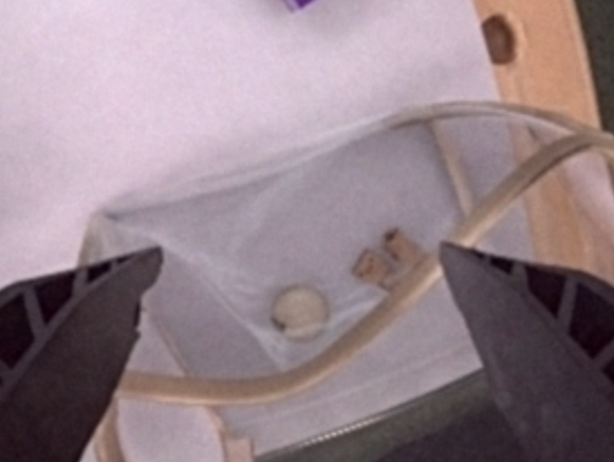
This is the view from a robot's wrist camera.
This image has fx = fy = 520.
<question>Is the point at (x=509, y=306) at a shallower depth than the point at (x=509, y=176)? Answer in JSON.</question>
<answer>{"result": true}</answer>
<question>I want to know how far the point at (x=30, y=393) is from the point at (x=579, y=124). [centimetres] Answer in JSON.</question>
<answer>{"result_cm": 19.3}</answer>
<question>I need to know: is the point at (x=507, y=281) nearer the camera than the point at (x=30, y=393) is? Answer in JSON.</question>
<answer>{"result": false}</answer>
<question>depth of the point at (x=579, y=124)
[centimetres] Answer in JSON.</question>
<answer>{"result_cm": 17.6}</answer>
